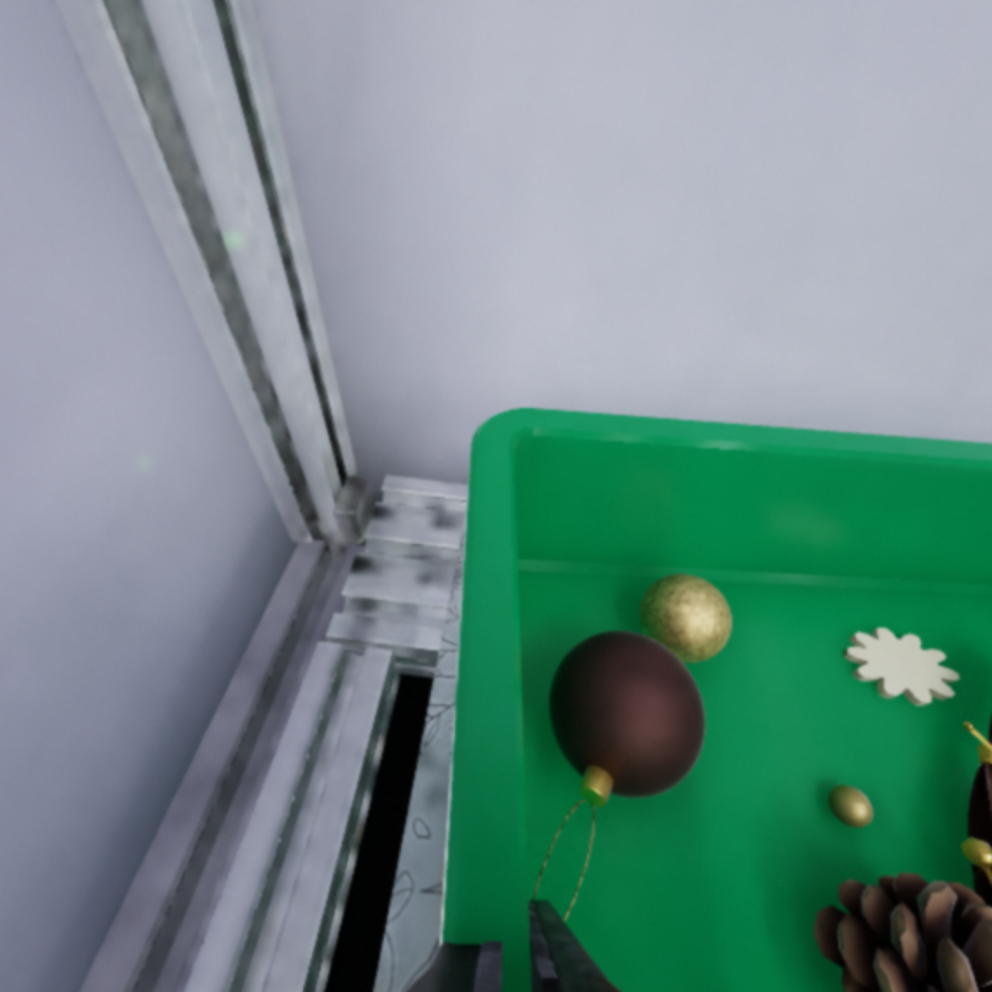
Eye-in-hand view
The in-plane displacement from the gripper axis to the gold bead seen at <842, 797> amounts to 9.1 cm to the right and 1.8 cm down.
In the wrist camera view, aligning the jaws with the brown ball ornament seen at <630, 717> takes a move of 2.8 cm to the right and 1.7 cm up.
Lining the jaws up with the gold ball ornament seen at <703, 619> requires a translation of 5.9 cm to the right and 2.3 cm up.
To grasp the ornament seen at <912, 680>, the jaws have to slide right.
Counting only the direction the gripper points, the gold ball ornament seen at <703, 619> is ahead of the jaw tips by 5.7 cm.
